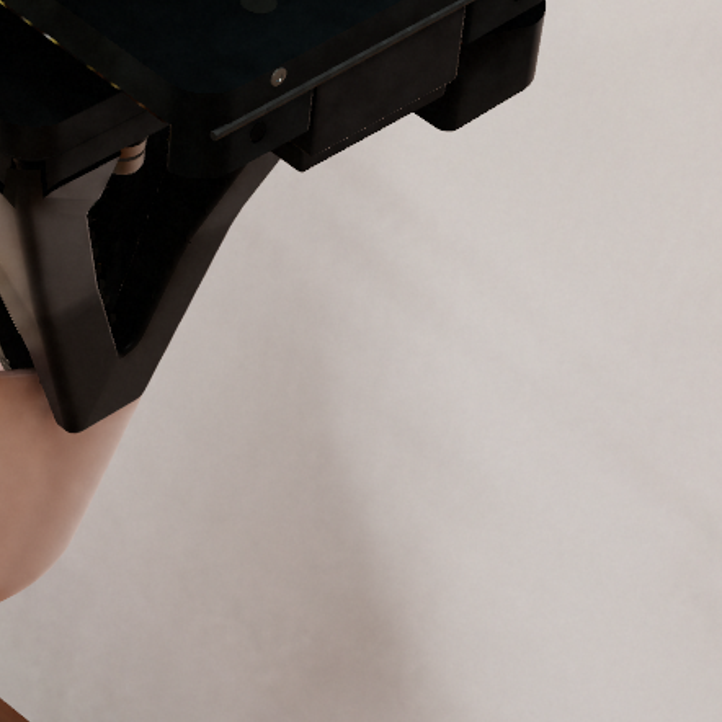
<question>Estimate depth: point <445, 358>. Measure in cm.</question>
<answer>84.3 cm</answer>
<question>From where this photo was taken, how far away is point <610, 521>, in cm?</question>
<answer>84.0 cm</answer>
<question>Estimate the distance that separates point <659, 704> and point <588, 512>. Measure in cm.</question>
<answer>4.6 cm</answer>
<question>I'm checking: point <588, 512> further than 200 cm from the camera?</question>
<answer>nope</answer>
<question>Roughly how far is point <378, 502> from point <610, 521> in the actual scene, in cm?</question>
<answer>5.3 cm</answer>
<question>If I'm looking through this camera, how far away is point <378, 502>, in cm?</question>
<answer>85.6 cm</answer>
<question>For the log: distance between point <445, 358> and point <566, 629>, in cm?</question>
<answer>6.6 cm</answer>
